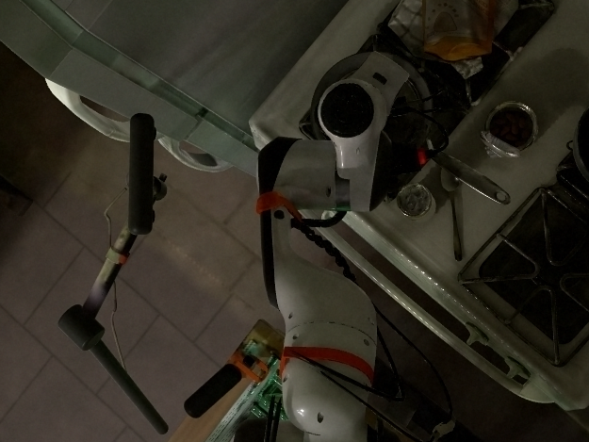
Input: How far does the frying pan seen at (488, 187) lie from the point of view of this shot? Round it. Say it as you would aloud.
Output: Five feet.
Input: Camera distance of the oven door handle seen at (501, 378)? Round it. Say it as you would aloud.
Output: Six feet.
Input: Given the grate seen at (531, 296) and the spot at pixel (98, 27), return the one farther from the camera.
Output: The grate seen at (531, 296).
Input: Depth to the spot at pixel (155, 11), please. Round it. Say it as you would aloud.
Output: Four feet.
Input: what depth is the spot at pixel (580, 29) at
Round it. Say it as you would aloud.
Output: Five feet.
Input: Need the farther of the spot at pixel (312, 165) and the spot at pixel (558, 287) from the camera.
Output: The spot at pixel (558, 287).
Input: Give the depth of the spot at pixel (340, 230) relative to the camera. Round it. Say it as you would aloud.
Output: Eight feet.
